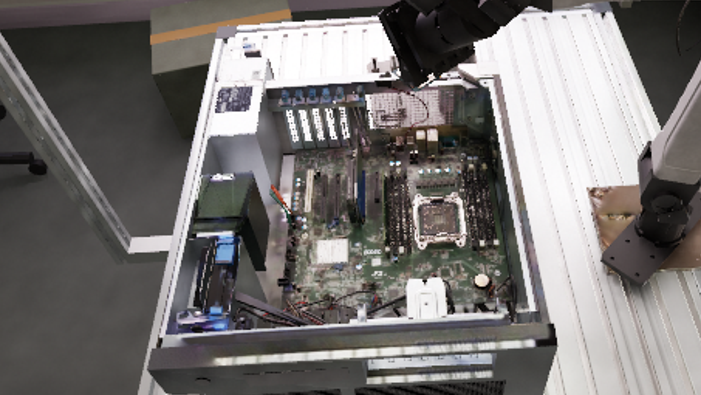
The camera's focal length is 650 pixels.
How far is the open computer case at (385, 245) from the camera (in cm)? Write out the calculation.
Real size ≈ 42.7 cm
Opposite edges: (182, 230), (536, 257)
Size in pixels = sqrt((536 - 182)^2 + (257 - 230)^2) = 355 px
Depth = focal length * real size / size in pixels = 650 * 42.7 / 355 = 78.2 cm
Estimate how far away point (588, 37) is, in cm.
126.8
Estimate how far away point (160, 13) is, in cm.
220.6
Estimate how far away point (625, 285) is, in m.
0.93
